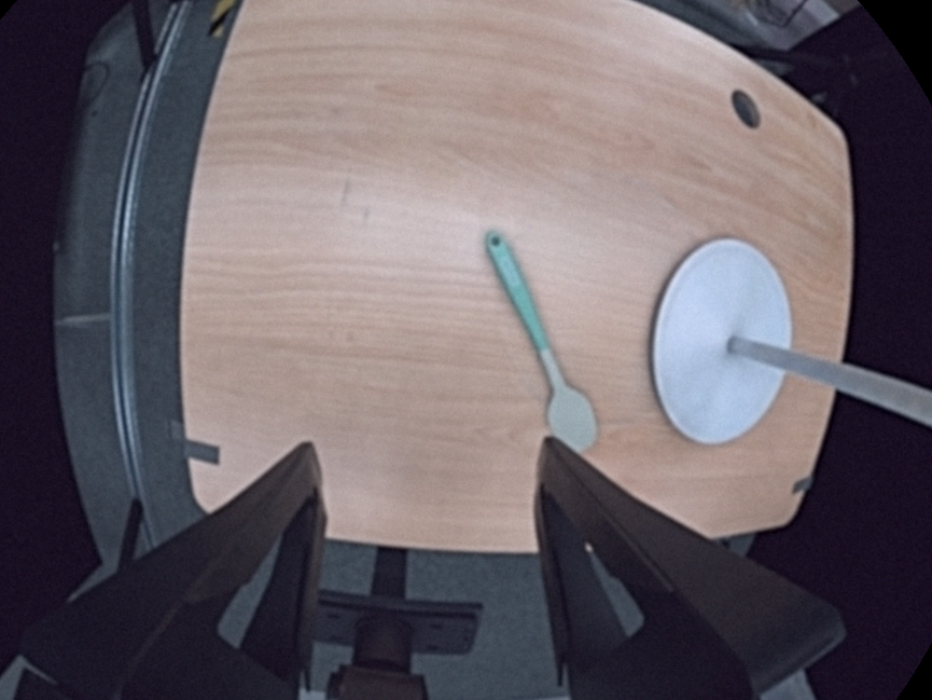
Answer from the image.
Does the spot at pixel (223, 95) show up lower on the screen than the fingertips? no
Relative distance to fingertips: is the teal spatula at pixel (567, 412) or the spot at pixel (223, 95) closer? the teal spatula
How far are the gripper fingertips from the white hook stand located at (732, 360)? about 36.7 cm
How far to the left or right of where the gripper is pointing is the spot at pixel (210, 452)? 20.8 cm left
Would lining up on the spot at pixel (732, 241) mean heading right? yes
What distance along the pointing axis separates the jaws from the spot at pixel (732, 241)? about 22.7 cm
